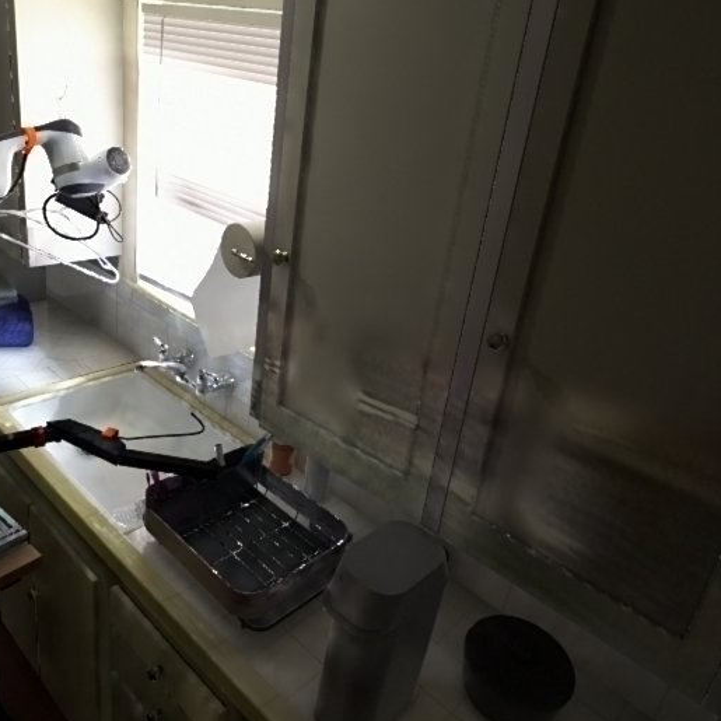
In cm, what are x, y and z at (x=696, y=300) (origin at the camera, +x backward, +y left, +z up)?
(-78.6, -39.4, 7.2)

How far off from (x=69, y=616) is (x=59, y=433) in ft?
2.42

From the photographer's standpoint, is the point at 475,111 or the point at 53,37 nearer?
the point at 475,111

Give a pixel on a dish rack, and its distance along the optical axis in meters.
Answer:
[269,555], 1.435 meters

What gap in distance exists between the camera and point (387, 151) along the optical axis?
3.298ft

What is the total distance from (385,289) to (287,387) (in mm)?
329

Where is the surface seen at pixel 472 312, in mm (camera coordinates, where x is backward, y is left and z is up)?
(-976, -166, 73)

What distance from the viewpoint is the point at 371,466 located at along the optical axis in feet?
3.88

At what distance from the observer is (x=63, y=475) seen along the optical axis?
1638 mm

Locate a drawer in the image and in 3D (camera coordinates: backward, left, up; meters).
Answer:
(123, 653), at (-1.493, 0.548, -0.674)

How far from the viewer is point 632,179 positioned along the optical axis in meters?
0.80

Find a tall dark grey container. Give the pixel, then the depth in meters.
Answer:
[385,664], 1.064 meters

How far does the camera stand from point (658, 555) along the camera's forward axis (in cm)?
89.3

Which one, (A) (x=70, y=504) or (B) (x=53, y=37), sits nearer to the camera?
(A) (x=70, y=504)

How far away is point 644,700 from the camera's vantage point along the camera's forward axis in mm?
1302

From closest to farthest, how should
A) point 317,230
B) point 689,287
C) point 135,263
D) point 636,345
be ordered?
point 689,287
point 636,345
point 317,230
point 135,263

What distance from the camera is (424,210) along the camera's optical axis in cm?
99.1

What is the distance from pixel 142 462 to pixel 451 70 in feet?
2.79

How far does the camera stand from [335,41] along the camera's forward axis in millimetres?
1011

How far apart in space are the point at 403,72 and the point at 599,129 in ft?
1.01
